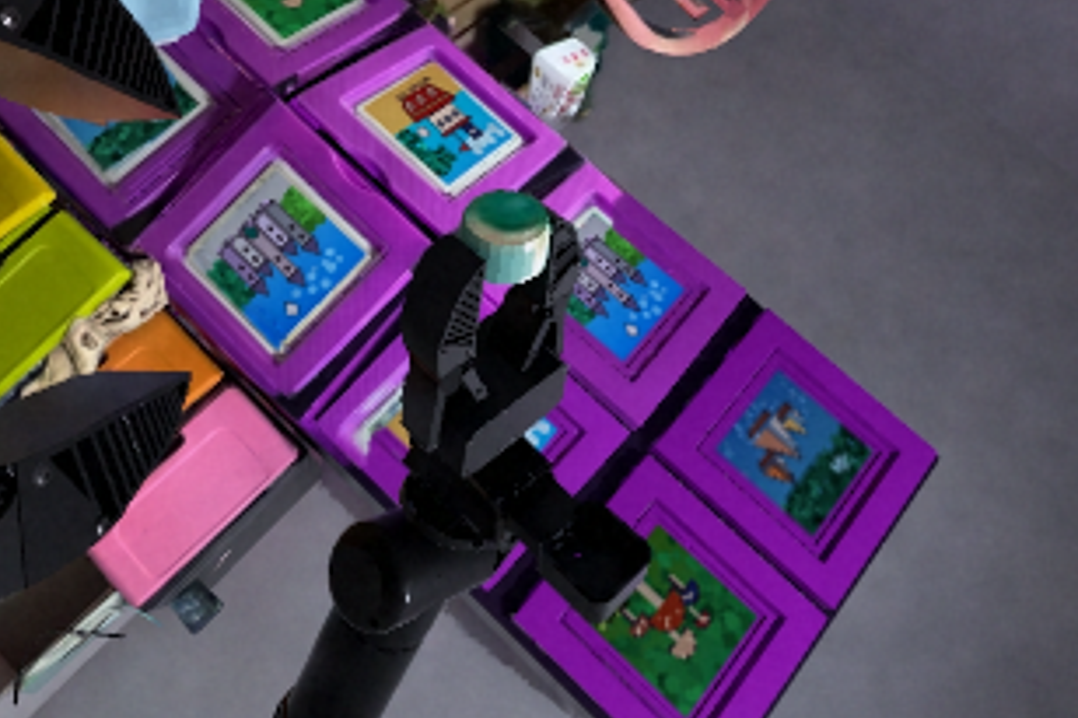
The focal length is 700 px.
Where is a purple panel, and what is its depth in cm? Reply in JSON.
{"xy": [663, 674], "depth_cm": 101.4}
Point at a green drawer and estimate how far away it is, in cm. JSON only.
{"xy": [19, 309], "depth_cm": 102.2}
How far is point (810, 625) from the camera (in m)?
1.040
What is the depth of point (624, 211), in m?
1.238
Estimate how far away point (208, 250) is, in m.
1.121
